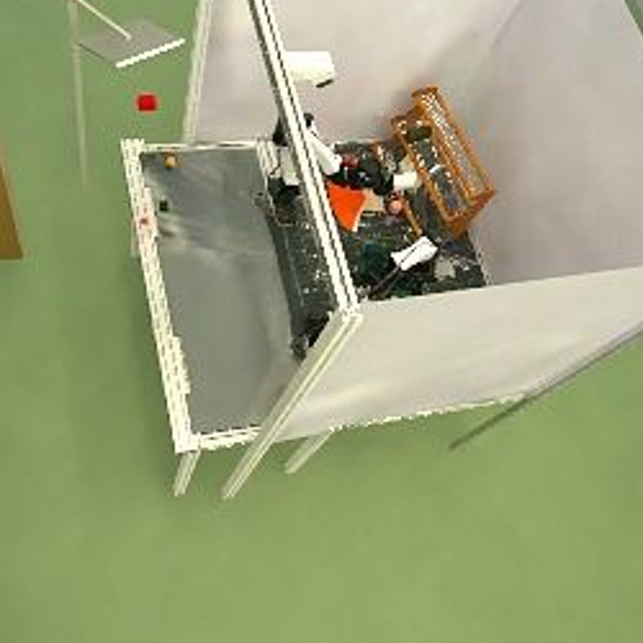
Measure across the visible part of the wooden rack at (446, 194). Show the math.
True size: about 52.8 cm
Edges: (399, 115), (465, 230)
Size in the image = sqrt((465 - 399)^2 + (230 - 115)^2) = 133 px
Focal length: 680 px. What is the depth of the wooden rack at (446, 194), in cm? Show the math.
Distance = focal length * true size / size in the image = 680 * 52.8 / 133 = 270.0 cm
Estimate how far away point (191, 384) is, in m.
2.252
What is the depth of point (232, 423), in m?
2.235
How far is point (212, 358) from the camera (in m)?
2.303
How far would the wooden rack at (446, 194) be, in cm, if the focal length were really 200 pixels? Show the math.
Distance = focal length * true size / size in the image = 200 * 52.8 / 133 = 79.4 cm
